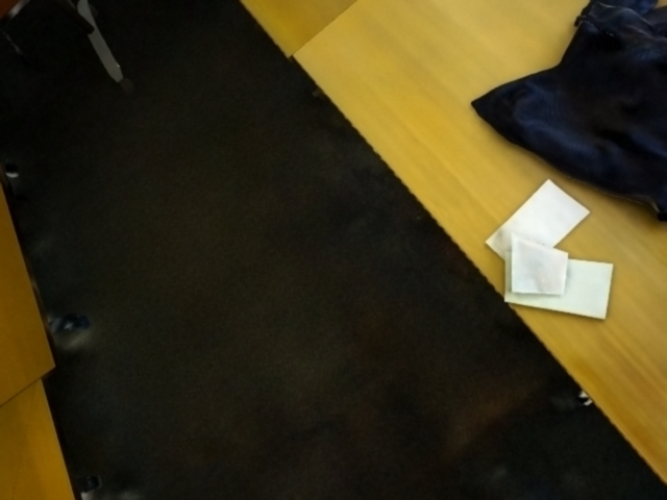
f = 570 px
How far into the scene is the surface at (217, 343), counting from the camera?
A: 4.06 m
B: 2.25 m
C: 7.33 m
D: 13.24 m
B: 2.25 m

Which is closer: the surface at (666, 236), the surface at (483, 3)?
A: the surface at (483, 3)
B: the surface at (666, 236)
B: the surface at (666, 236)

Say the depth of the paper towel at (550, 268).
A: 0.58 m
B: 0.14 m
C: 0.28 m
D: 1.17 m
D: 1.17 m

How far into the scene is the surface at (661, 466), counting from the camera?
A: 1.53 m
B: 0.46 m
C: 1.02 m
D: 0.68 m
C: 1.02 m

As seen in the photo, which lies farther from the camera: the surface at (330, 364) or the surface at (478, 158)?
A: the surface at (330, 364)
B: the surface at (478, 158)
A: the surface at (330, 364)

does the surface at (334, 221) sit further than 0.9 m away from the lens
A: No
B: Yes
B: Yes

